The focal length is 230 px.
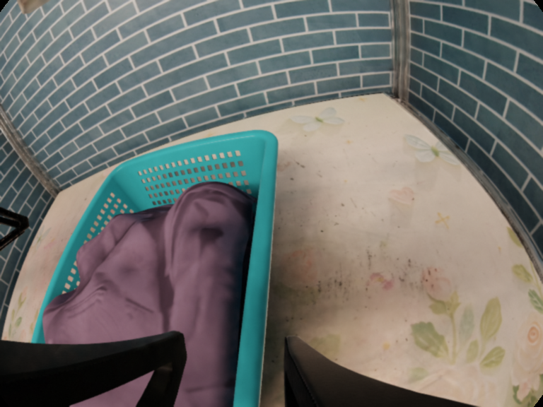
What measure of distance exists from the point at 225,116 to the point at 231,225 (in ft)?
1.46

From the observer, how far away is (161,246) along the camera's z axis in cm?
17.0

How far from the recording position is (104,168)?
59.2 cm

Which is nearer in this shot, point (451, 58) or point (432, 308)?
point (432, 308)

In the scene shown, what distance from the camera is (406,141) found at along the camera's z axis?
347 mm

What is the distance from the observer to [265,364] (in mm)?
181

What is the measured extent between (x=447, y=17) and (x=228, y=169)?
1.614 feet

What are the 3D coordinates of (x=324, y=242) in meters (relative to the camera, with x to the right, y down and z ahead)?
(0.061, 0.046, 0.259)

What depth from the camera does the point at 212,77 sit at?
45.9 cm

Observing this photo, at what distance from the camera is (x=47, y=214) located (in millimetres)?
502

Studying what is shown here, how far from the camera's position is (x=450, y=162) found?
11.55 inches

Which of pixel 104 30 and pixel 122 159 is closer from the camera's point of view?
pixel 104 30

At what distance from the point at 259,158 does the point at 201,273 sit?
15.9 centimetres

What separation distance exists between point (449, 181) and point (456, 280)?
0.16 metres

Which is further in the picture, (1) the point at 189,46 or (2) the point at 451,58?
(1) the point at 189,46

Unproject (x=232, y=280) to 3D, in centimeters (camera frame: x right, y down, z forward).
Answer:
(-2.5, 5.0, 14.2)

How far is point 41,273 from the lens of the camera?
32.9cm
